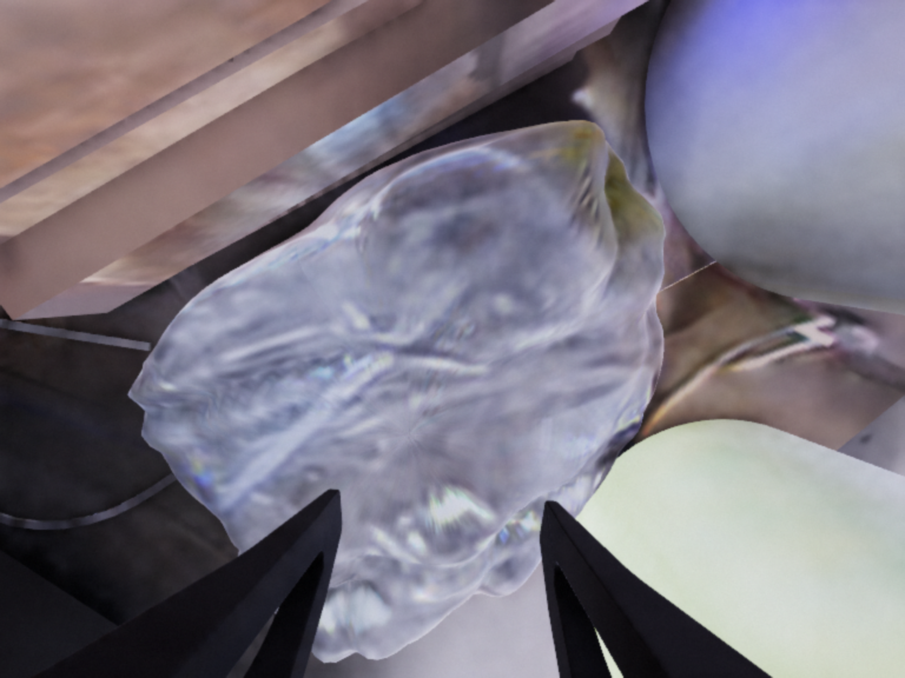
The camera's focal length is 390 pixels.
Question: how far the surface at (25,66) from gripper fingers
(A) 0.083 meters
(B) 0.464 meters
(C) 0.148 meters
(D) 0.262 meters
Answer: (C)

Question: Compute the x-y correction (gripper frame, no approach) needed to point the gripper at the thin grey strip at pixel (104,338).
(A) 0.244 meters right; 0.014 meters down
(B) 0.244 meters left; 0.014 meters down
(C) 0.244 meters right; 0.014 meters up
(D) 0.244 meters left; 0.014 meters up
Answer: (B)

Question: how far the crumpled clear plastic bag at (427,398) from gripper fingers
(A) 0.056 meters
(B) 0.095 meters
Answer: (B)

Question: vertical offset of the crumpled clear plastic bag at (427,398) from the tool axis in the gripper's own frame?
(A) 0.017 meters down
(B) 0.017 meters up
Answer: (A)

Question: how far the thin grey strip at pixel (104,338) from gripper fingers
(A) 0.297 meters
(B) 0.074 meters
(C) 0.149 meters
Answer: (A)

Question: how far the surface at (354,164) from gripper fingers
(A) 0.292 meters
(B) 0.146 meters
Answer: (B)

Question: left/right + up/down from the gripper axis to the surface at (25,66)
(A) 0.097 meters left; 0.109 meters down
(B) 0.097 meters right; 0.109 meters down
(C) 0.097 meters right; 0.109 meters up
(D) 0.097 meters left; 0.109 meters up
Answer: (D)

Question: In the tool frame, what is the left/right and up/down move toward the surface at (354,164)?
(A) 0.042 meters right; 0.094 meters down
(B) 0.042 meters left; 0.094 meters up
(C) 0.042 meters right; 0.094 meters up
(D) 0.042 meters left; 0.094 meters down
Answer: (B)

